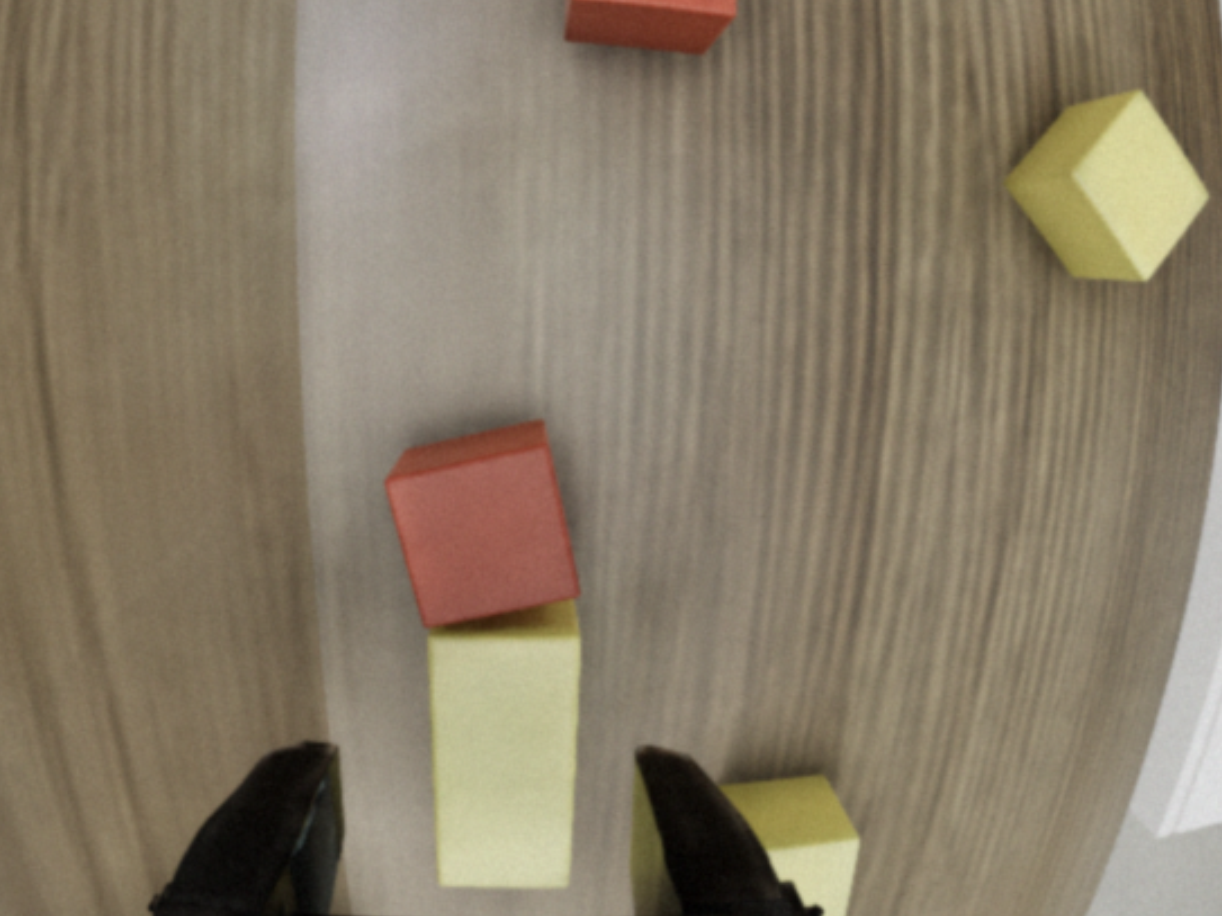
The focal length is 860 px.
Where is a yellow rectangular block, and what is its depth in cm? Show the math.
Location: (475, 714)
Endpoints: (432, 742), (576, 742)
Apparent span = 576 − 432 = 144 px
Real span ≈ 2.8 cm
Depth = focal length × real span / apparent span = 860 × 2.8 / 144 = 16.7 cm
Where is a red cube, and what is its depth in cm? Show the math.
Location: (505, 516)
Endpoints: (400, 543), (562, 507)
Apparent span = √((562 − 400)² + (543 − 507)²) = 166 px
Real span ≈ 2.9 cm
Depth = focal length × real span / apparent span = 860 × 2.9 / 166 = 15.0 cm
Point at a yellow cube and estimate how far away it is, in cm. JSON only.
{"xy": [1085, 192], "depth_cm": 13.0}
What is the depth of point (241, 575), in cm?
18.3
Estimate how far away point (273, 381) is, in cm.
17.1
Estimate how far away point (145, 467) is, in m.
0.177
